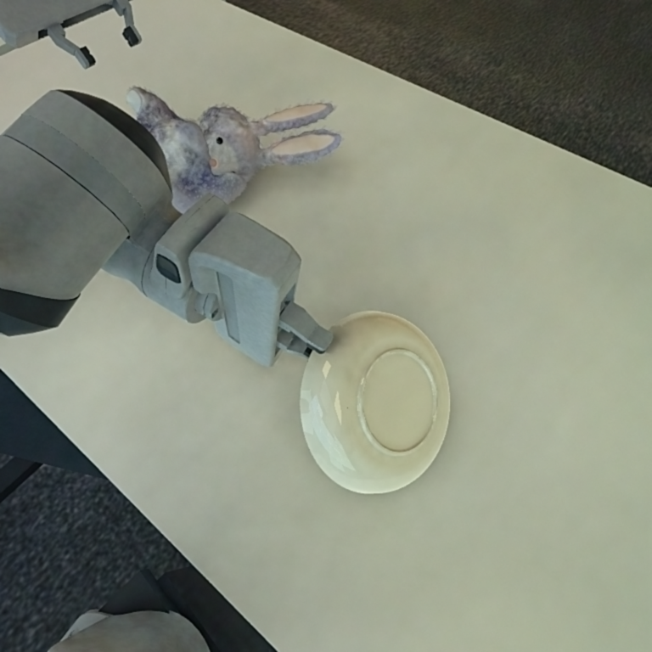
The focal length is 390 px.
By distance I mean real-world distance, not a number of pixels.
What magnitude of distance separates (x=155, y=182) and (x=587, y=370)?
0.506m

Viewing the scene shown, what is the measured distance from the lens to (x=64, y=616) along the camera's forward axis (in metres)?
0.962

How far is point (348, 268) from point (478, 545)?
35.5 cm

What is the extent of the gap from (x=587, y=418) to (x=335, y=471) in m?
0.308

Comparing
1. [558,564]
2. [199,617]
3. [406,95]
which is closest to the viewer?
[558,564]

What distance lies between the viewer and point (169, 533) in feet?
1.275

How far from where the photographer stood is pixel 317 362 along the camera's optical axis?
1.150 ft

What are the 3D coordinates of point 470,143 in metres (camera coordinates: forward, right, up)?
(0.666, 0.246, 0.310)

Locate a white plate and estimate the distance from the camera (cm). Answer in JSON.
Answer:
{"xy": [390, 442], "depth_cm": 35.9}

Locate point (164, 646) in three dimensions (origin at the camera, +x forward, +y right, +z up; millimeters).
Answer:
(336, -139, -275)

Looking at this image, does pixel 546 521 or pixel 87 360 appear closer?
pixel 546 521

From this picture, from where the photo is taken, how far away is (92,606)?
0.972 metres

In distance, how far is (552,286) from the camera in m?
0.532

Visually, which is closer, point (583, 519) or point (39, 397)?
point (583, 519)

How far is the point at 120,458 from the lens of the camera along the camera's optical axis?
42.1 centimetres

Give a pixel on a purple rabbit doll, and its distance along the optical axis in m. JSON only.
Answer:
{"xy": [223, 147], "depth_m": 0.536}

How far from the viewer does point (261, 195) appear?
0.604m

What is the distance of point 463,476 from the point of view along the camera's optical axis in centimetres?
41.7

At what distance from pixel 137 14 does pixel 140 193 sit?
0.858 m
